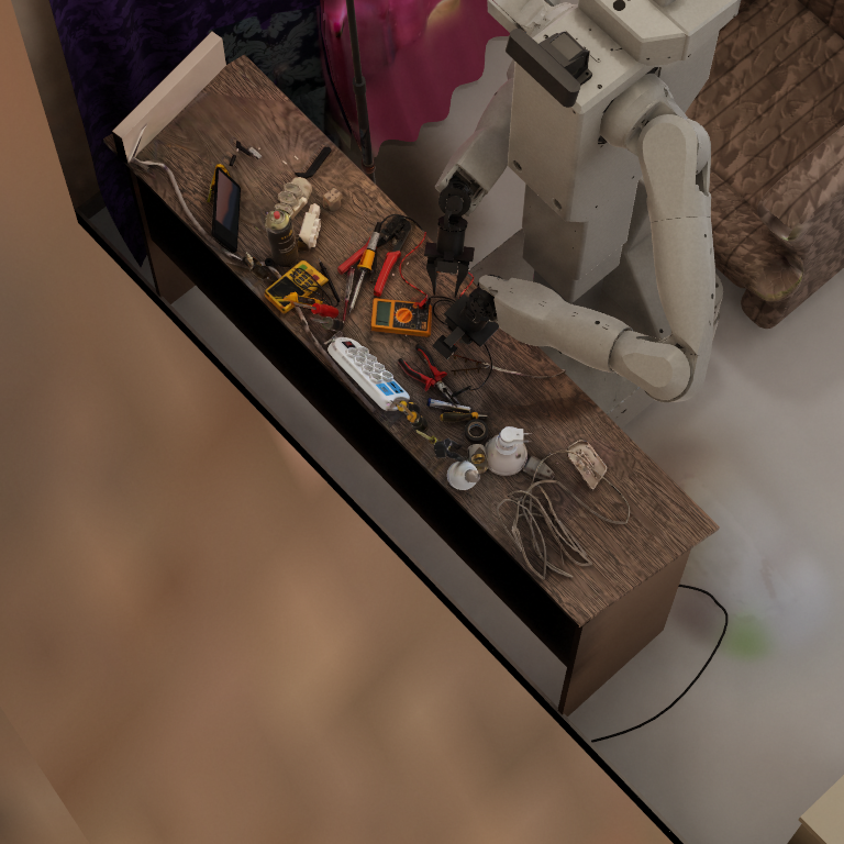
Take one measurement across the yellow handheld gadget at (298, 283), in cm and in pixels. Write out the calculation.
Real size: about 12.2 cm
Edge pixels: (273, 305), (316, 269)
Apparent size = sqrt((316 - 273)^2 + (305 - 269)^2) = 56 px
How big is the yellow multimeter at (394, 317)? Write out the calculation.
Real size: about 12.9 cm
Edge pixels: (371, 317), (431, 317)
Apparent size = 431 - 371 = 60 px
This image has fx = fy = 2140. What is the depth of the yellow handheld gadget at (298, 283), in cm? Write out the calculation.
Depth = focal length * real size / apparent size = 2140 * 12.2 / 56 = 466.2 cm
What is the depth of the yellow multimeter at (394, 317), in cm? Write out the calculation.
Depth = focal length * real size / apparent size = 2140 * 12.9 / 60 = 460.1 cm
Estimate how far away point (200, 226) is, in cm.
464.5
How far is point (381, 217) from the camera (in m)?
4.667
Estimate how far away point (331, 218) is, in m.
4.665
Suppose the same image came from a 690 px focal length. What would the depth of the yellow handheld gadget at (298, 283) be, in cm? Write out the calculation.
Depth = focal length * real size / apparent size = 690 * 12.2 / 56 = 150.3 cm
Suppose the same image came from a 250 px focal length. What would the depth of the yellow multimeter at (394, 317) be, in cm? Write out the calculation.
Depth = focal length * real size / apparent size = 250 * 12.9 / 60 = 53.8 cm
